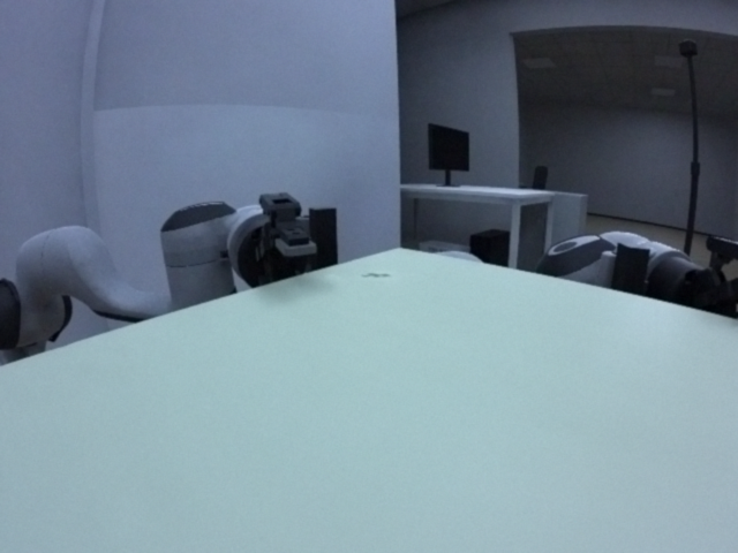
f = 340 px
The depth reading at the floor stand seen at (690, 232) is 105 cm.
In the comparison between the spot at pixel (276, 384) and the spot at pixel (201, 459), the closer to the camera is the spot at pixel (201, 459).
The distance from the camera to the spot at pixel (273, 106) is 144 cm.
